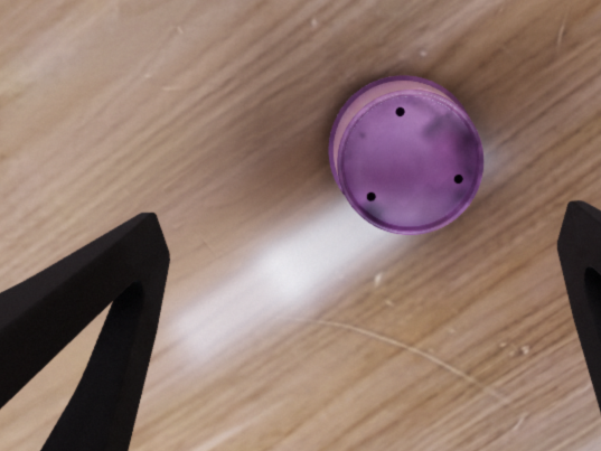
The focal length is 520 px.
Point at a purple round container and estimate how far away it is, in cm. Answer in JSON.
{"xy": [435, 154], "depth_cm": 17.6}
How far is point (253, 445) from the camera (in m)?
0.24
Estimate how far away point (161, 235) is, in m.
0.11
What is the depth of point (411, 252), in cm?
22.2
